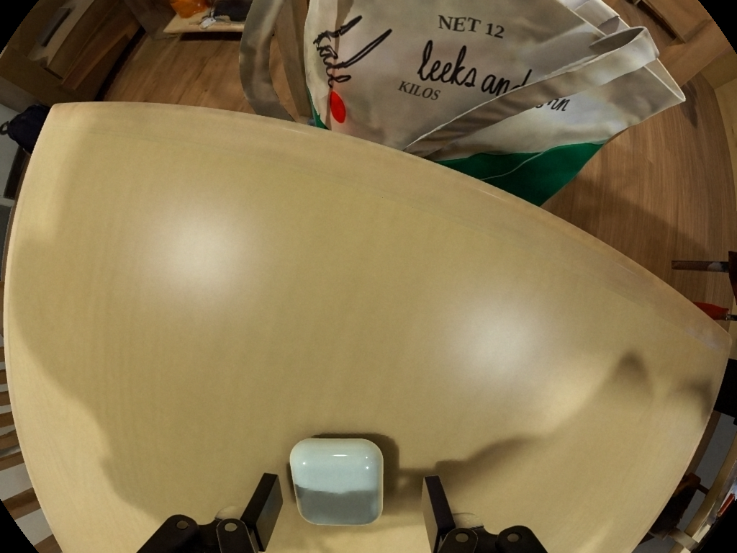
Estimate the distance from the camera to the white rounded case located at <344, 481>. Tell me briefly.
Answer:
Depth: 10.9 cm.
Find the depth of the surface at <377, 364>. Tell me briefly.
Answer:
About 13.1 cm from the camera.
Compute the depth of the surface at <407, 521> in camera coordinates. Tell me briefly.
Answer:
Close to 13.2 cm.
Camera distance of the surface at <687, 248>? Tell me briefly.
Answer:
Depth: 95.9 cm.
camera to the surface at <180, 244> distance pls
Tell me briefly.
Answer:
About 12.7 cm.
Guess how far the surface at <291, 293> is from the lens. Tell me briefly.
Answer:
Depth: 12.9 cm.
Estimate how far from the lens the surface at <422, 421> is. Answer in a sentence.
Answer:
I'd estimate 13.1 cm.
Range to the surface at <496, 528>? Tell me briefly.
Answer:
About 13.4 cm.
